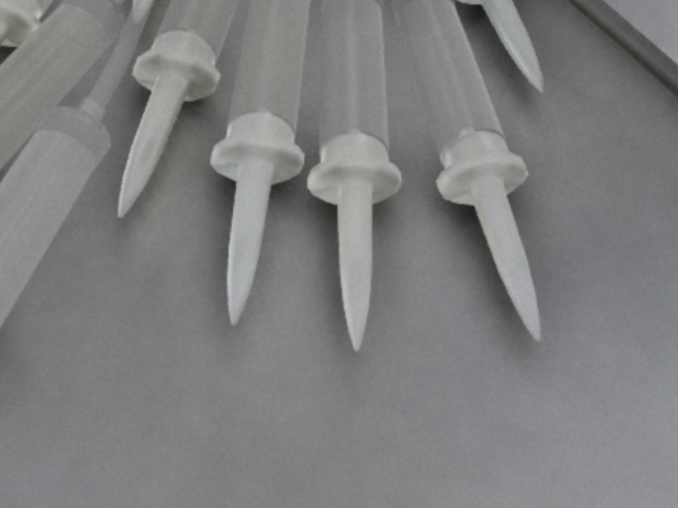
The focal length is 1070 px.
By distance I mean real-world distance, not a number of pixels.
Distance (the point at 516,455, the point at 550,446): 0.5 cm.
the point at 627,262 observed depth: 17.9 cm.
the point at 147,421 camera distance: 16.9 cm.
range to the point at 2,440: 16.9 cm.
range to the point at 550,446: 16.2 cm.
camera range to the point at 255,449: 16.5 cm.
